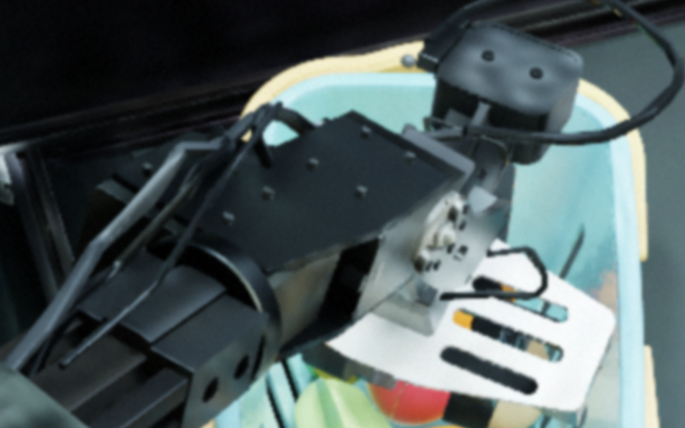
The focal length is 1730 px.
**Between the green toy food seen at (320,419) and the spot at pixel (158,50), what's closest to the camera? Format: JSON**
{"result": "green toy food seen at (320,419)"}

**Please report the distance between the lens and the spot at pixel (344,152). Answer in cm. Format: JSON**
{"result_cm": 52.7}

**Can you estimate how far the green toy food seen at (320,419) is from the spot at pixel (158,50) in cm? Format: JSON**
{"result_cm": 24.7}

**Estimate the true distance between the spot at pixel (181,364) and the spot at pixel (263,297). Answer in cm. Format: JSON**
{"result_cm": 3.8}

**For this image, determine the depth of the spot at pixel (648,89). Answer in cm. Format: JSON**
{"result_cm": 101.8}

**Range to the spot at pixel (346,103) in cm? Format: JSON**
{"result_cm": 84.0}

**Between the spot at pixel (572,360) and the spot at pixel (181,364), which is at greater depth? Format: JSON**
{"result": "spot at pixel (572,360)"}

